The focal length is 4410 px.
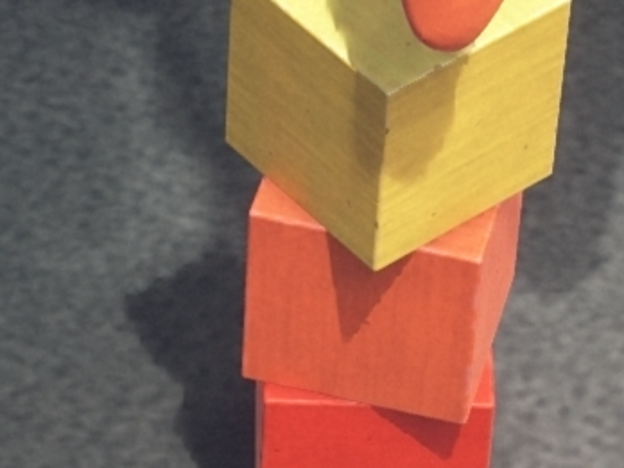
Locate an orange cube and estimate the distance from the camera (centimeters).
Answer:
[418,338], 55.4 centimeters

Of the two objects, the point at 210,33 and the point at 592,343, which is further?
the point at 210,33

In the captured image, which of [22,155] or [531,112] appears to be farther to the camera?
[22,155]

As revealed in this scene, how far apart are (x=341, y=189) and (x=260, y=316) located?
29 mm

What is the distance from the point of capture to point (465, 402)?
560mm

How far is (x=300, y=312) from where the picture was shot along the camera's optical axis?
0.557m

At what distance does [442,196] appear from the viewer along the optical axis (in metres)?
0.540

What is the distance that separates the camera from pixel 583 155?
2.114 feet

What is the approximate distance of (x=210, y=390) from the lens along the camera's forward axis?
60.7 cm

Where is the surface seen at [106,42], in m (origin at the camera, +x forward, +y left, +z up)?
(0.658, 0.031, 0.029)

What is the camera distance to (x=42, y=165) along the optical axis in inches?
25.11

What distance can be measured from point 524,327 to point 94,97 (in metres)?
0.076

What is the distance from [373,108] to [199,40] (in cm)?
13.9

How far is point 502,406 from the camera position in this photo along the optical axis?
1.993 ft

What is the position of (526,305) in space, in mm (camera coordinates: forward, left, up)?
(622, -30, -10)

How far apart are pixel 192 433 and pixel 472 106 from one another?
89mm

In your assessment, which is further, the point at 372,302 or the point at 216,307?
the point at 216,307

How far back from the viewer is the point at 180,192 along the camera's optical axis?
2.084 feet

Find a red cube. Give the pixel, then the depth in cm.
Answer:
(311, 450), 57.2 cm
